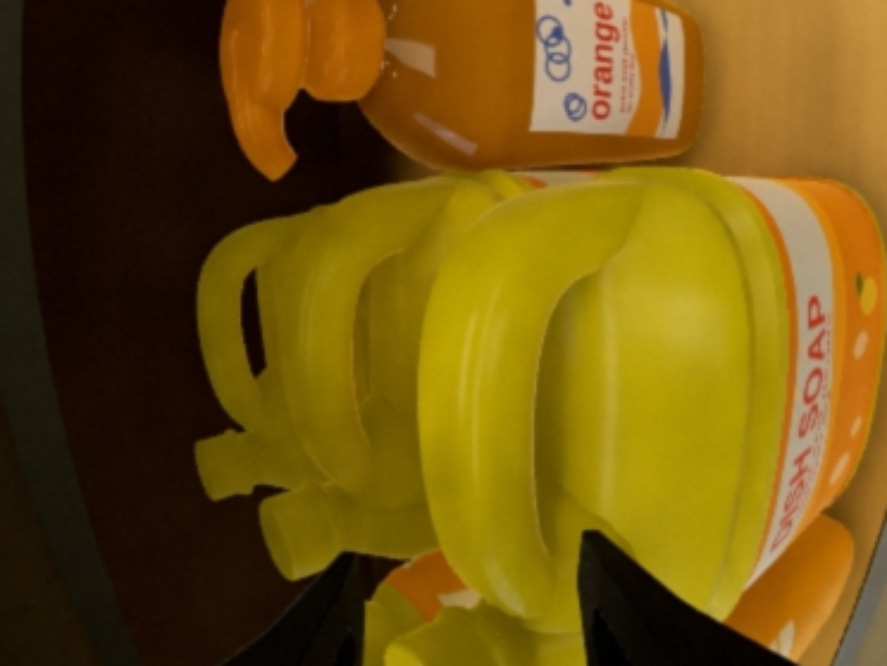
Tell me which way, left or right, the TCP should go for the orange pump soap bottle at 492,25.
right

Which one is less far from the gripper tips: the point at 809,619 or the yellow dish soap jug at 592,301?
yellow dish soap jug at 592,301

How far ahead of your fingertips is the orange pump soap bottle at 492,25, counting only the way the gripper faces? Give it in centimetres.
11.9

